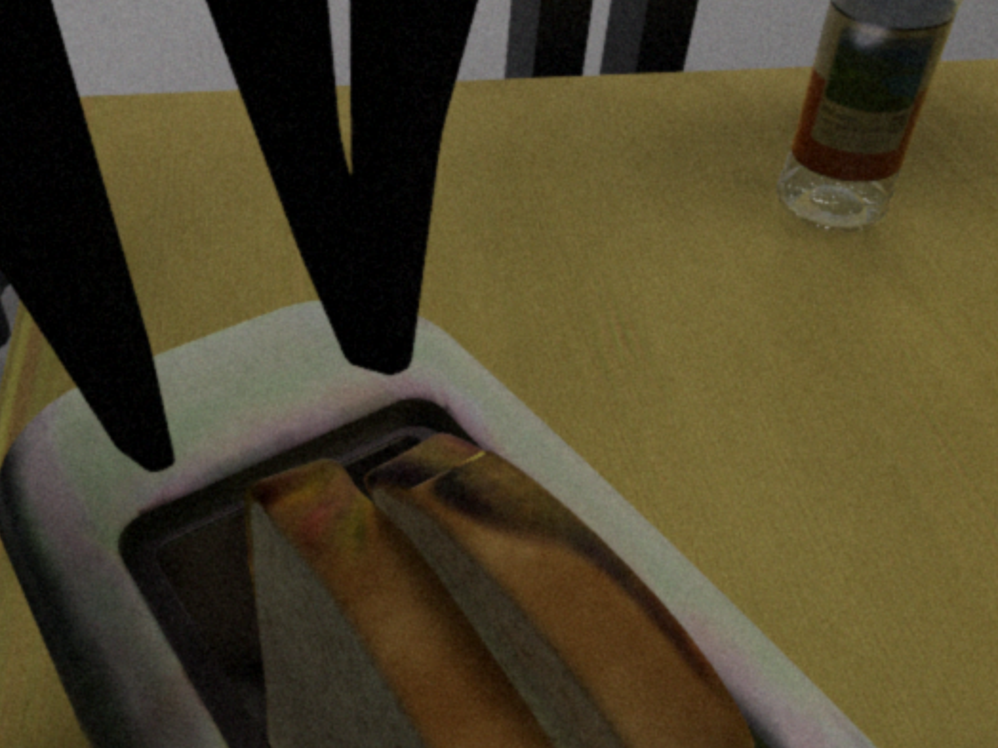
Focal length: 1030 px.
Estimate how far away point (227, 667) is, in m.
0.292
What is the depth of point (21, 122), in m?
0.094
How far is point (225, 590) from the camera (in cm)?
26.9
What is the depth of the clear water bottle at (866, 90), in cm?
53.2
